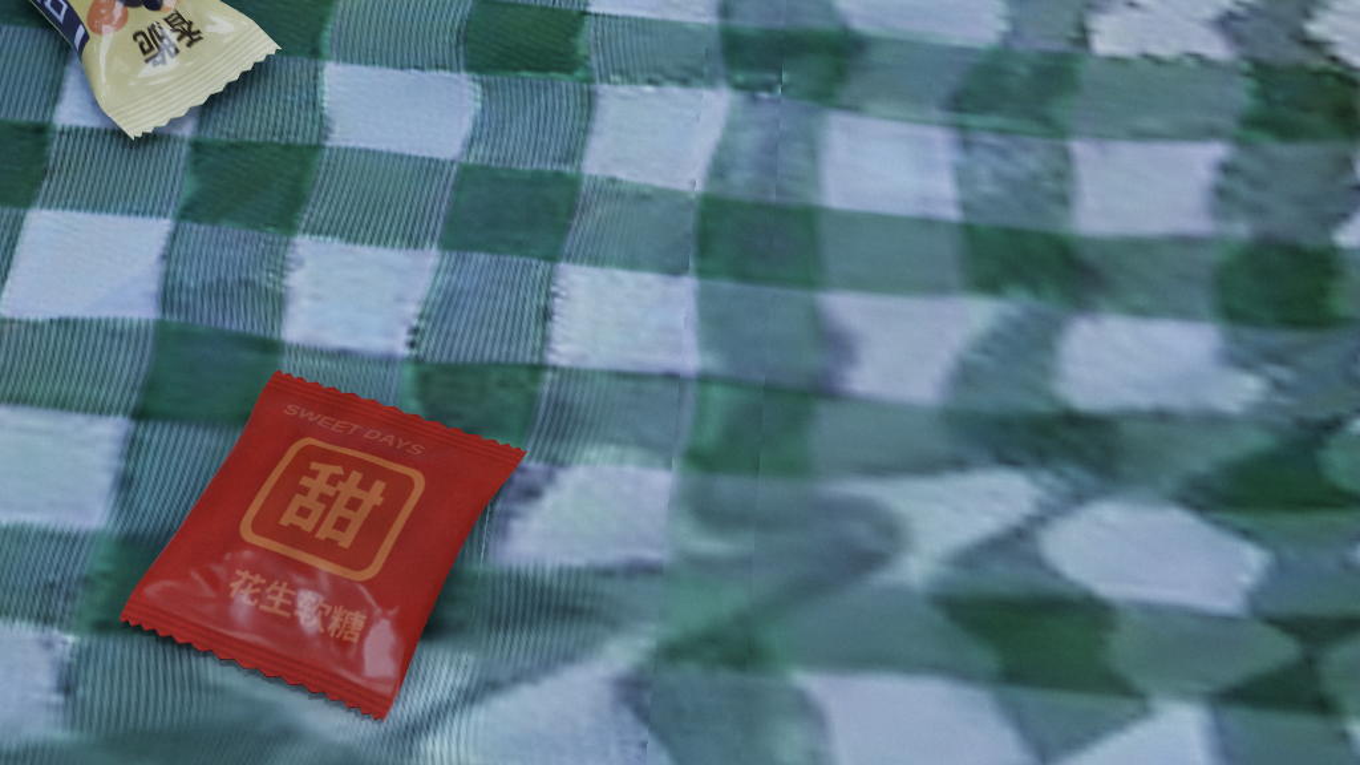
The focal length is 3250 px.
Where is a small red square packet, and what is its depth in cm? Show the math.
Pixel: (353, 513)
Edges: (212, 477), (438, 597)
Span in pixels = √((438 - 212)² + (597 - 477)²) = 256 px
True span ≈ 5.3 cm
Distance = focal length × true span / span in pixels = 3250 × 5.3 / 256 = 67.3 cm
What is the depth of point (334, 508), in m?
0.637
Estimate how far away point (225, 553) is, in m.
0.628
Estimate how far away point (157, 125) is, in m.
0.706
